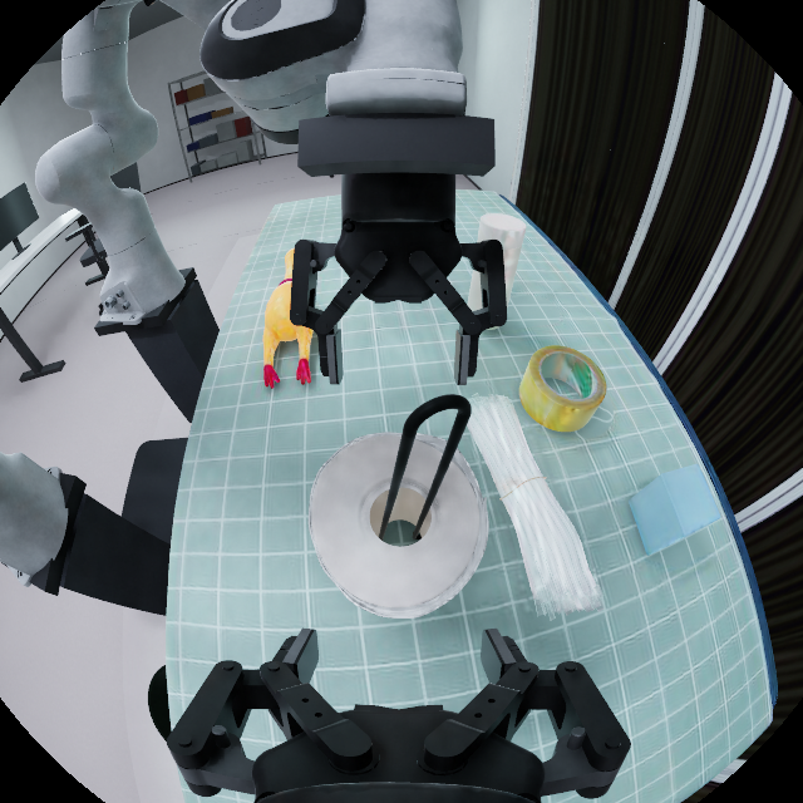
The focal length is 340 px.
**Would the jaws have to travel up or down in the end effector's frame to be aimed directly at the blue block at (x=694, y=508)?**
In the end effector's frame, pointing straight at the blue block at (x=694, y=508) requires the gripper to move up.

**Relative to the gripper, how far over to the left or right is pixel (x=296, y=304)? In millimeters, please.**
Lining my fingers up with pixel (x=296, y=304) takes a sideways move of 70 millimetres left.

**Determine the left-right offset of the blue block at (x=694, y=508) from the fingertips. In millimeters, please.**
The off-center distance of the blue block from the gripper centerline is 298 millimetres right.

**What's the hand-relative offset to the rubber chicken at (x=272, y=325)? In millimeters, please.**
The move that takes the tool tip to the rubber chicken, in its own frame, is 177 millimetres left, 273 millimetres up and 258 millimetres forward.

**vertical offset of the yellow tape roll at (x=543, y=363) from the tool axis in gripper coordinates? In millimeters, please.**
In the gripper frame, the vertical correction needed to align with the yellow tape roll at (x=543, y=363) is 212 millimetres up.

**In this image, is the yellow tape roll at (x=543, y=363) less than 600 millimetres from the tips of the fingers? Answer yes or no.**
yes

